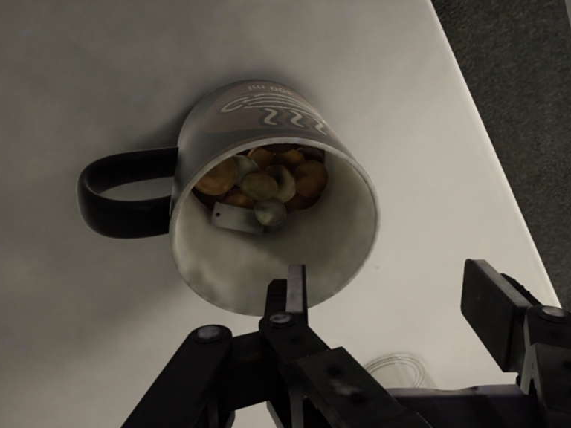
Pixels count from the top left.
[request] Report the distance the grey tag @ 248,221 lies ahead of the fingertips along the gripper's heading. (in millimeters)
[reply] Roughly 83 mm
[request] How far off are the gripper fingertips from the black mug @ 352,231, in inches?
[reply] Roughly 1.9 in
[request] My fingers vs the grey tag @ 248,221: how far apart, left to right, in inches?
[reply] Left by 2.4 in
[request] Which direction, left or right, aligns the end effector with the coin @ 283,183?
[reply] Left
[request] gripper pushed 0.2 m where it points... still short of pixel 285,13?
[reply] No
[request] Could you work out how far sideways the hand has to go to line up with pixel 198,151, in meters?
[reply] Left by 0.072 m
